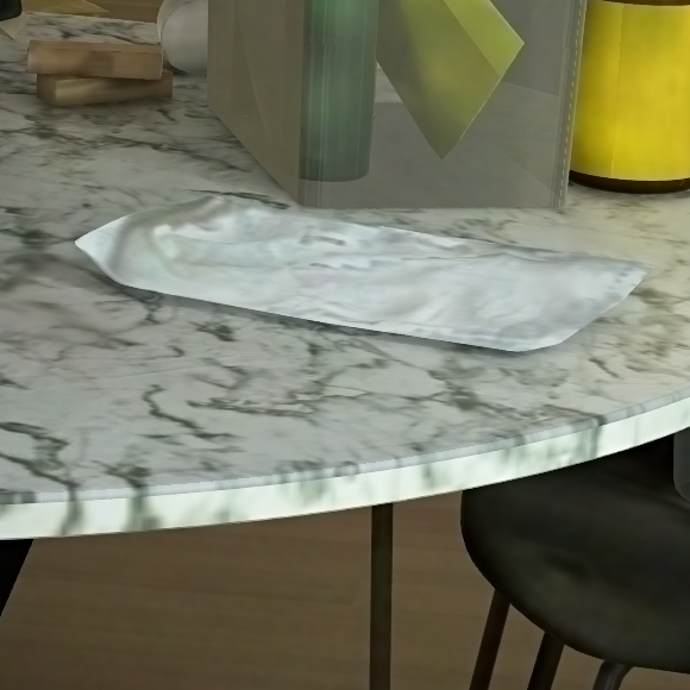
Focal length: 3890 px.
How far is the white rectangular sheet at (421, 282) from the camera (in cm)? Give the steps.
True size ≈ 24.6 cm
Edge pixels: (91, 231), (606, 311)
Size in the image = √((606 − 91)² + (311 − 231)²) = 521 px
Depth = focal length × true size ÷ size in the image = 3890 × 24.6 ÷ 521 = 183.7 cm
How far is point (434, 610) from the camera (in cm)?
367.2
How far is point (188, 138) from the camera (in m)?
2.123
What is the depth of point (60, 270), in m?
1.824
